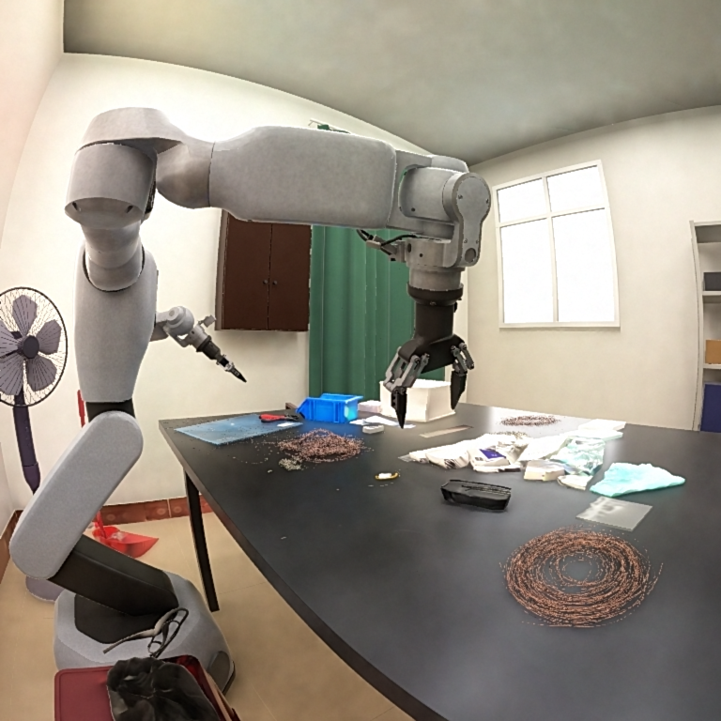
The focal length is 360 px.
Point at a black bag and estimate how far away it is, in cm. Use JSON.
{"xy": [142, 689], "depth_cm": 30.3}
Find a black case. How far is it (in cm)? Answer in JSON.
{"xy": [469, 497], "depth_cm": 51.0}
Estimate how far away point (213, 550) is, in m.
1.504
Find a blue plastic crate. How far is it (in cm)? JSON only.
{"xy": [310, 406], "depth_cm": 117.7}
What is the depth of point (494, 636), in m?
0.232
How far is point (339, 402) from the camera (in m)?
1.126
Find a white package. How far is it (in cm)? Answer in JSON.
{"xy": [496, 461], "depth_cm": 66.9}
